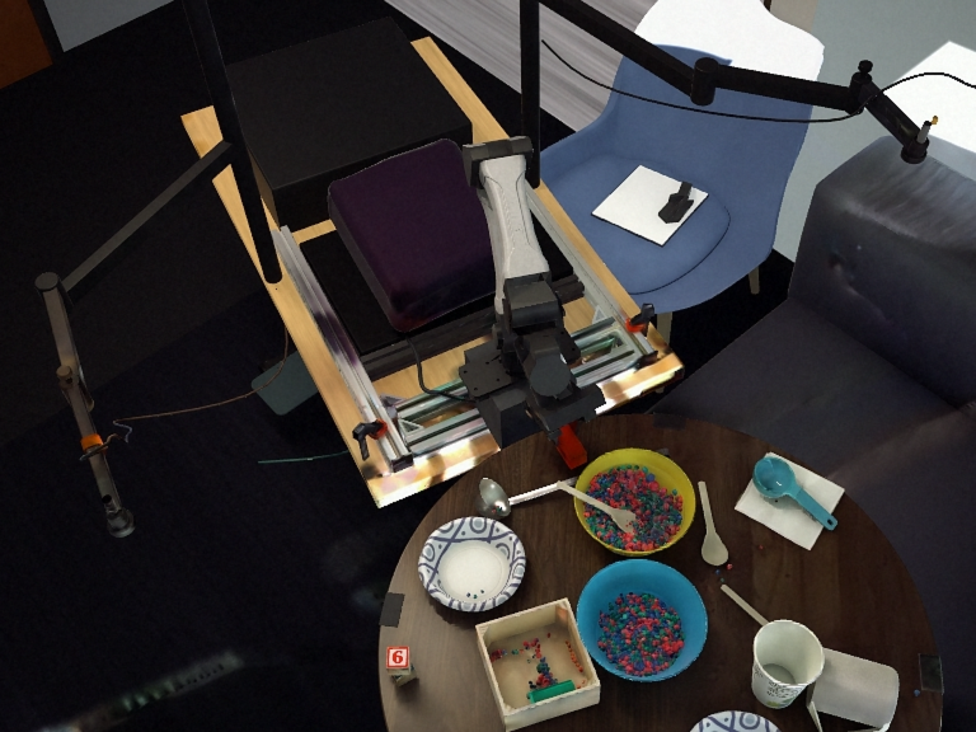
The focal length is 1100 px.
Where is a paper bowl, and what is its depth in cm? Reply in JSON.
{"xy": [473, 548], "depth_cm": 162.1}
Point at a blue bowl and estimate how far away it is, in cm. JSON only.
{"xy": [693, 608], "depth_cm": 150.0}
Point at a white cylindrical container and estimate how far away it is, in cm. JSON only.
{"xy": [864, 699], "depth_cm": 139.0}
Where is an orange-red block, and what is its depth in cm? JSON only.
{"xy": [576, 449], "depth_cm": 167.5}
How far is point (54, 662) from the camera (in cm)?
263.5
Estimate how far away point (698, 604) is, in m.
1.490
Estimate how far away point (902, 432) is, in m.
2.501
